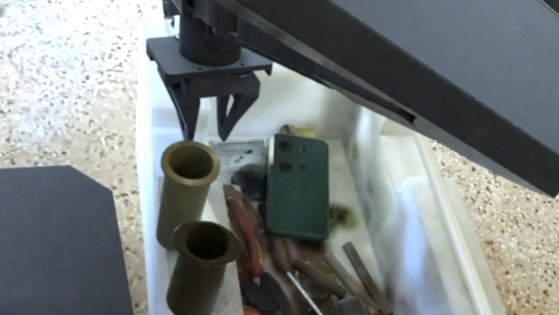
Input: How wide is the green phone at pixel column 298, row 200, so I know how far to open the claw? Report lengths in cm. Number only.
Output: 8.4
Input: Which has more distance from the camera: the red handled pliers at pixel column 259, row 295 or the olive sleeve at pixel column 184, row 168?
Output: red handled pliers
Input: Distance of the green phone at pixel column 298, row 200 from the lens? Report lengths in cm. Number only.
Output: 98.6
